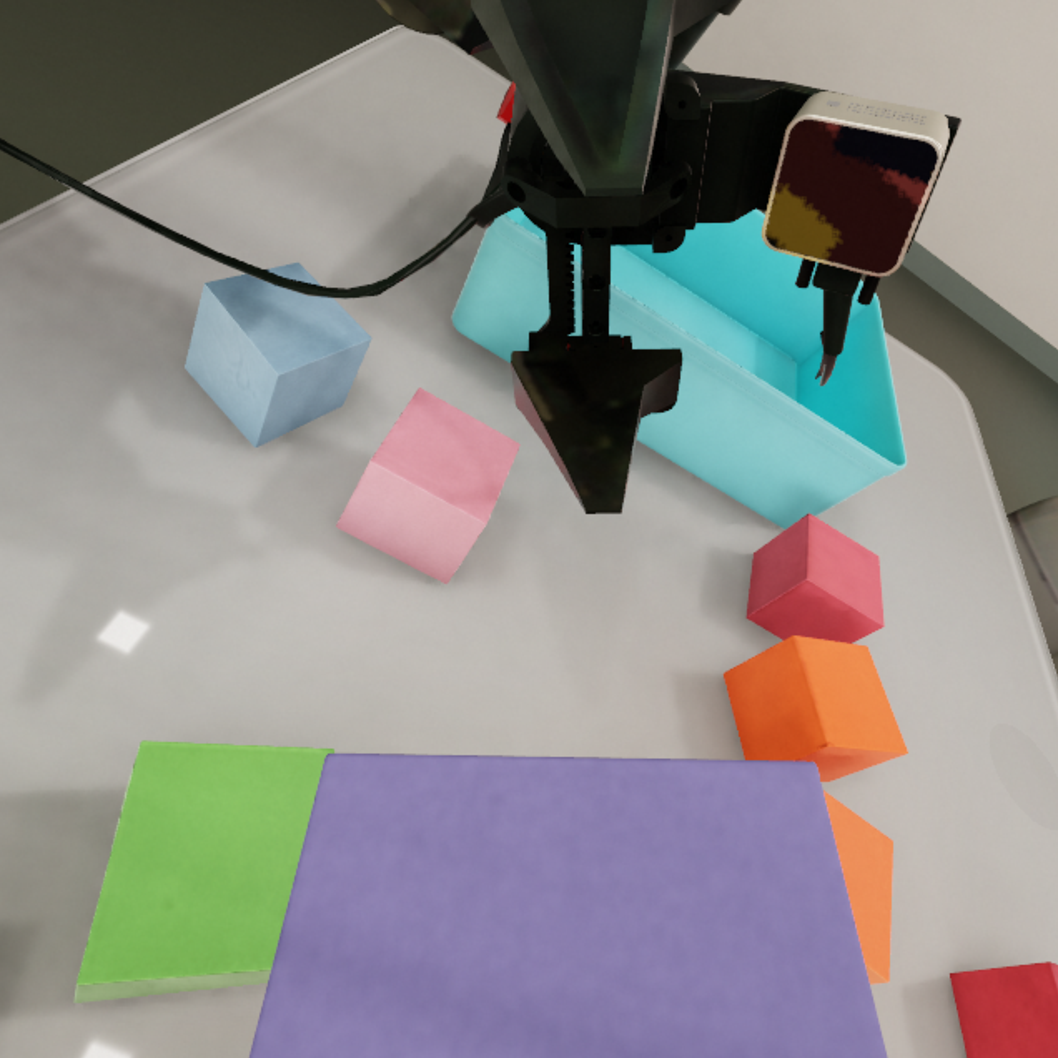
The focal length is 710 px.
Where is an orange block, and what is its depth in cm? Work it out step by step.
Pixel: (849, 714)
Edges: (738, 735), (881, 683)
Apparent size = √((881 − 738)² + (735 − 683)²) = 152 px
True size ≈ 8.4 cm
Depth = focal length × true size / apparent size = 710 × 8.4 / 152 = 39.2 cm
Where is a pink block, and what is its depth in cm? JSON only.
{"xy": [446, 486], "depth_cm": 33.2}
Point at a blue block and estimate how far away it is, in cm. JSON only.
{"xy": [242, 356], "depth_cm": 34.0}
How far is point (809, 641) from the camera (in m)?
0.39
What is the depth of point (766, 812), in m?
0.08
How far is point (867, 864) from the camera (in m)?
0.32
